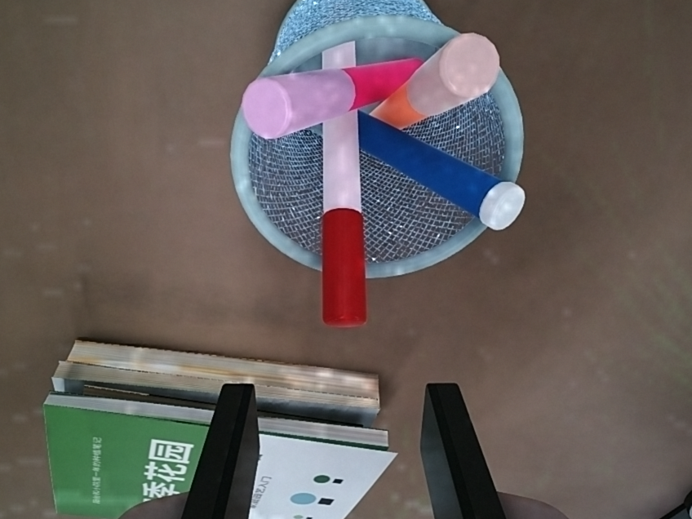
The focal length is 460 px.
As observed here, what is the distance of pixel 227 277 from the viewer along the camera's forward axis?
1.022 feet

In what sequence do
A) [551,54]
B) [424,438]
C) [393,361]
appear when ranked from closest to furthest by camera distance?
[424,438]
[551,54]
[393,361]

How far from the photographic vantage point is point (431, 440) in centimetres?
10.4

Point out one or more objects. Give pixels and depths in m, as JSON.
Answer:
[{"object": "blue marker", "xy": [387, 144], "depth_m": 0.172}, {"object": "red marker", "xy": [341, 184], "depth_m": 0.166}, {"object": "book", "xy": [156, 382], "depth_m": 0.333}]

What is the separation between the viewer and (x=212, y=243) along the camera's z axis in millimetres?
292

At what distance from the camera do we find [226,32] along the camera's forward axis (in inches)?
8.30

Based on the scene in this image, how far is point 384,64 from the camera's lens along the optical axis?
177mm

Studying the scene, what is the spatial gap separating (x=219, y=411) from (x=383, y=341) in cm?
27.0

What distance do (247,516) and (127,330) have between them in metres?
0.28

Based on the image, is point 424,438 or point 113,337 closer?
point 424,438

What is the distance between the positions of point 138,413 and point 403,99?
27.0cm

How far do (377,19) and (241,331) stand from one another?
0.27 m

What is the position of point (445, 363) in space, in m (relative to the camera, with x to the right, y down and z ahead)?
(0.080, 0.083, 0.381)

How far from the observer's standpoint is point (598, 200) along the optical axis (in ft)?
0.93

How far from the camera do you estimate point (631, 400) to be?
0.42 metres

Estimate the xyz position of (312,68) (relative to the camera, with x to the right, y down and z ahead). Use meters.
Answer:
(-0.017, -0.093, 0.222)

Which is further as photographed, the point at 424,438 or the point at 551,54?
the point at 551,54

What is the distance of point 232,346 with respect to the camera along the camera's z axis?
359 mm
